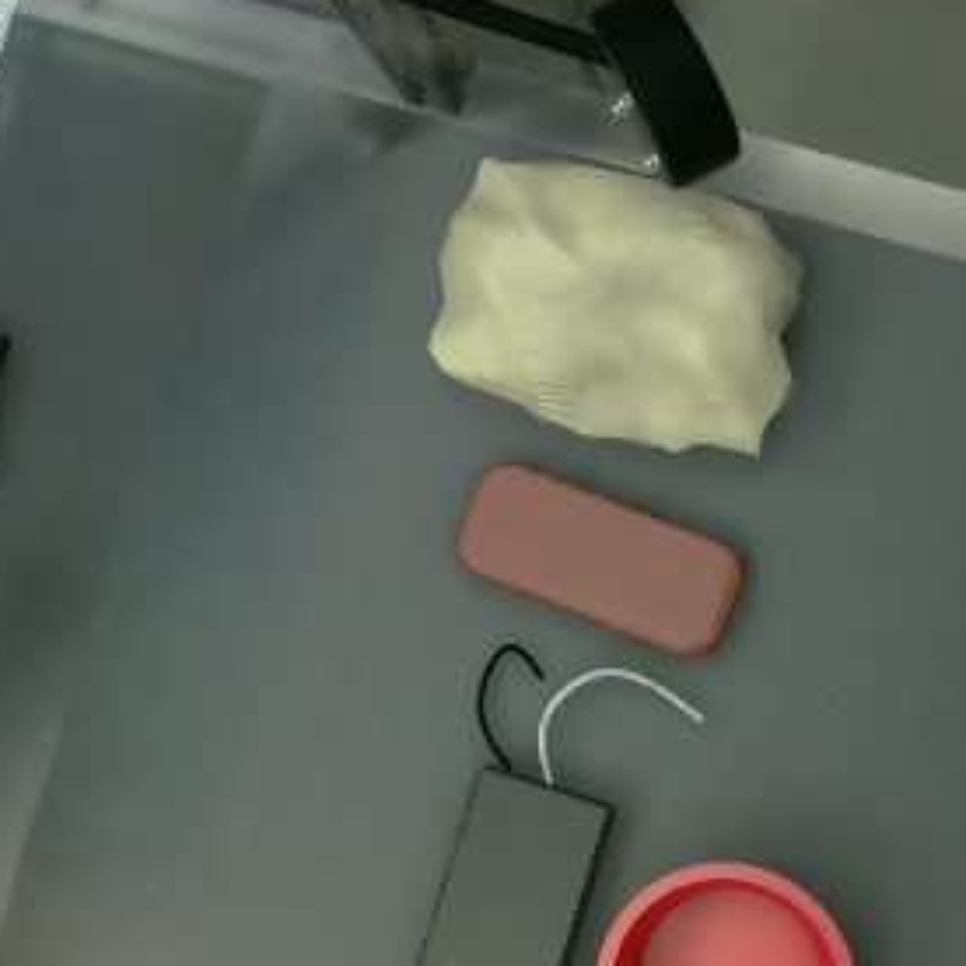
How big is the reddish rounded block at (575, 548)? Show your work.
True span ≈ 13.9 cm
Opposite edges: (469, 506), (734, 611)
Span in pixels = sqrt((734 - 469)^2 + (611 - 506)^2) = 285 px
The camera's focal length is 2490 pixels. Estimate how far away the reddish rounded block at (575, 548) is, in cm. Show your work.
Distance from the camera = focal length * true span / span in pixels = 2490 * 13.9 / 285 = 121.4 cm
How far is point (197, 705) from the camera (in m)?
1.253
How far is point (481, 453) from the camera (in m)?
1.240
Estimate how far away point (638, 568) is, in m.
1.205
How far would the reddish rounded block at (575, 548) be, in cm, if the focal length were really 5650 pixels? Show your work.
Distance from the camera = focal length * true span / span in pixels = 5650 * 13.9 / 285 = 275.6 cm
